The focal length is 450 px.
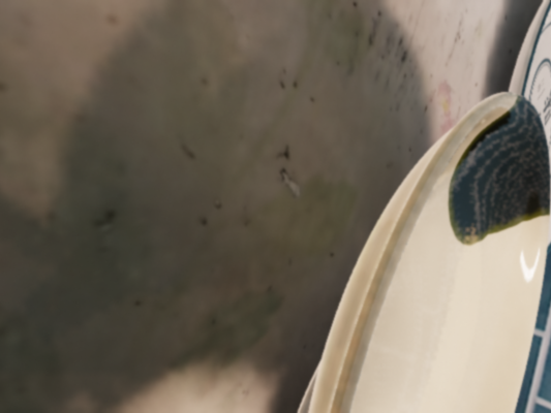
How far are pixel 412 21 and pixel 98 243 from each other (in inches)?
5.51

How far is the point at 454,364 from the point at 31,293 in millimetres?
139

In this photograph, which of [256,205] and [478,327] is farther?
[478,327]

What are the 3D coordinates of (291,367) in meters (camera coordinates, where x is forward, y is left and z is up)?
(0.157, -0.005, -0.056)

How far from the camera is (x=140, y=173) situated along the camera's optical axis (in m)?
0.102

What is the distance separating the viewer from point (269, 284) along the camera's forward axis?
140 mm

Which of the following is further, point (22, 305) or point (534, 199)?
point (534, 199)

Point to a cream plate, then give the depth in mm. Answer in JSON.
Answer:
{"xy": [469, 210], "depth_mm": 144}

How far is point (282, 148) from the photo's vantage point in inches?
5.25

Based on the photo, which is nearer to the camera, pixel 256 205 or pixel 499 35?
pixel 256 205

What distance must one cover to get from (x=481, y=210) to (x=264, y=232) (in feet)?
0.242

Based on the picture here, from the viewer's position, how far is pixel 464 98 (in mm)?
217

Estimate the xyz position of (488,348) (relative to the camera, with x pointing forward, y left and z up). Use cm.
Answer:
(17.8, -8.4, -5.6)

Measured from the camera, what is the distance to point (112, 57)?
93 mm

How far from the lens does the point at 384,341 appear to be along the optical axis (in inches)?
4.42

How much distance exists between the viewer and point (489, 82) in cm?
23.5

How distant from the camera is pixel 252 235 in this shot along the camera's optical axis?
0.131 meters
